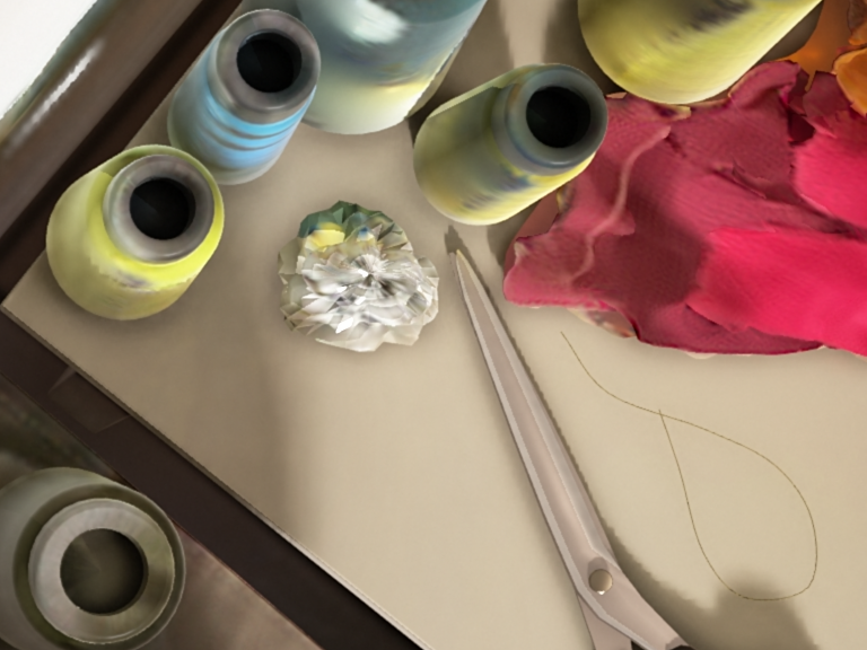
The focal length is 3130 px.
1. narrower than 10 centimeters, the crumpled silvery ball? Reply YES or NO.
YES
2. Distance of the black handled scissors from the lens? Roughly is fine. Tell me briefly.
That's 114 centimeters.
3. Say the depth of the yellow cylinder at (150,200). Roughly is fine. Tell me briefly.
102 centimeters from the camera.
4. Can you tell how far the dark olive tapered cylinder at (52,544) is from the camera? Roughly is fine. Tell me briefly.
98 centimeters.
